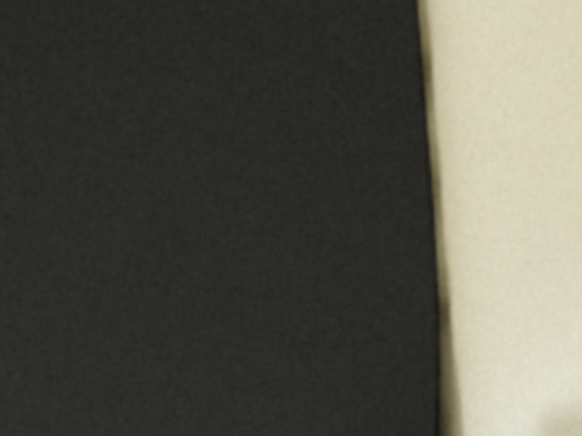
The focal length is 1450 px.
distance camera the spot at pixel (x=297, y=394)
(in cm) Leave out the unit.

25.2

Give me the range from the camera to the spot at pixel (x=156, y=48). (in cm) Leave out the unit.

26.5

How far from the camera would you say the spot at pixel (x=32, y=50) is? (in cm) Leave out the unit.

28.3

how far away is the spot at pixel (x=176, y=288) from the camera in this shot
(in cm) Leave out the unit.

26.7

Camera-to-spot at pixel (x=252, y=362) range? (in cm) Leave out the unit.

25.8

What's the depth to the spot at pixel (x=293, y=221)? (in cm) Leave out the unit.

25.1

